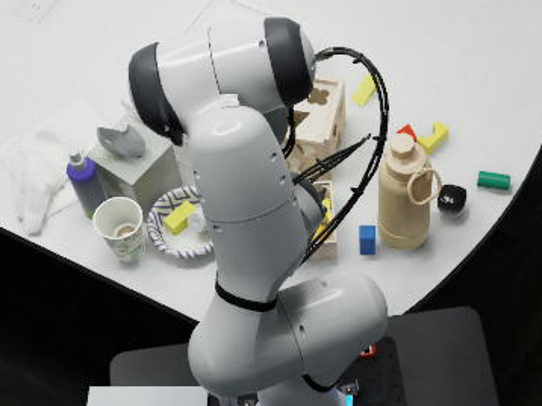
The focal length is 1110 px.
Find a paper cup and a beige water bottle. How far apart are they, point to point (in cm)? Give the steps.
Paper cup: at (120, 214), depth ≈ 201.5 cm
Beige water bottle: at (412, 223), depth ≈ 195.5 cm
Gap across the image ≈ 52.6 cm
Depth gap = 201.5 - 195.5 = 6.0 cm
Total distance = sqrt(gap across the image^2 + depth gap^2) = sqrt(52.6^2 + 6.0^2) = 52.9 cm
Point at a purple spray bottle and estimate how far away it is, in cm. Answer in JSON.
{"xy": [88, 194], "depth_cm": 200.4}
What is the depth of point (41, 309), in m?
2.844
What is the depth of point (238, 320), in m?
1.315
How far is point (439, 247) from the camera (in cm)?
204.2
